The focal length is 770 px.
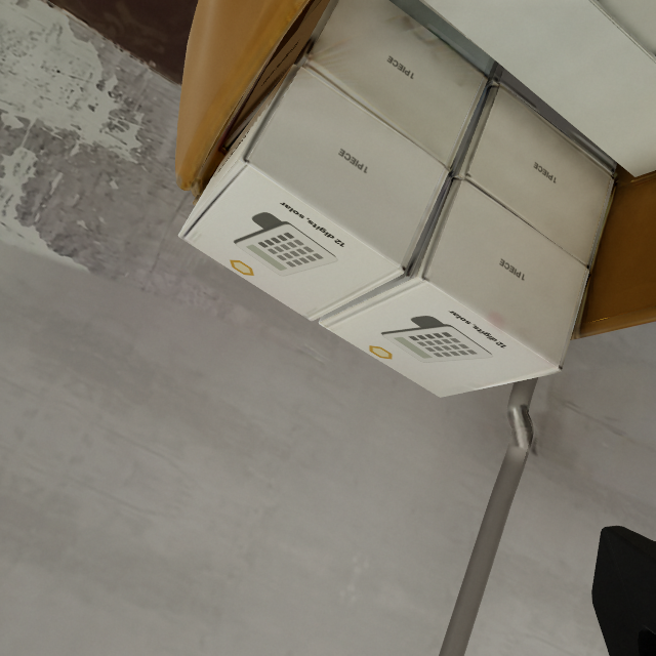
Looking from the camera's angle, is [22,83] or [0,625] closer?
[0,625]

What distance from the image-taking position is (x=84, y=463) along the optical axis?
0.759m

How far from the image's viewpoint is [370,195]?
495mm

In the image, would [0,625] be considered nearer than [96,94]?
Yes

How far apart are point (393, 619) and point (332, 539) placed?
4.40 inches

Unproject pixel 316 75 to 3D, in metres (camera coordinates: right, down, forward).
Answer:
(-0.008, -0.163, 0.497)

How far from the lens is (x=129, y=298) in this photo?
814 millimetres

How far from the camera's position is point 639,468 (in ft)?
3.361

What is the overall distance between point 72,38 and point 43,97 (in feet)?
0.270

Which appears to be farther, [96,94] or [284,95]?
[96,94]

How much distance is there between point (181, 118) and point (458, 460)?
52.5 centimetres

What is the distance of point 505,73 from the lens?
56.8cm

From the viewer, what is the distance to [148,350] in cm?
80.9

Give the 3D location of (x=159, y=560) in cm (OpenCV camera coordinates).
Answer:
(-16.8, 23.2, 76.6)

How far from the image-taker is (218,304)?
0.851 meters

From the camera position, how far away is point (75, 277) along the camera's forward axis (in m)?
0.797

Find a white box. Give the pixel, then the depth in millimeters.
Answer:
(328, 191), 483 millimeters

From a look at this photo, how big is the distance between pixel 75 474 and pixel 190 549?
13.8cm
